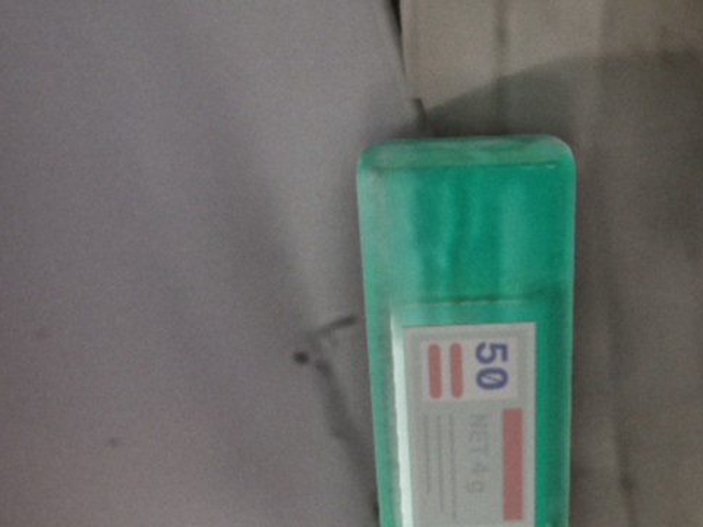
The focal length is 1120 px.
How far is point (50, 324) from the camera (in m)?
0.14
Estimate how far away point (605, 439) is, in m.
0.15
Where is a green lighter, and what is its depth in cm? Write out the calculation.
Position in the image: (469, 390)
Opposite edges: (366, 330), (572, 330)
Size in pixels = 572 - 366 = 206 px
Physical size ≈ 2.5 cm
Distance = focal length * physical size / size in pixels = 1120 * 2.5 / 206 = 13.6 cm
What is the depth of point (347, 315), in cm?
14.4
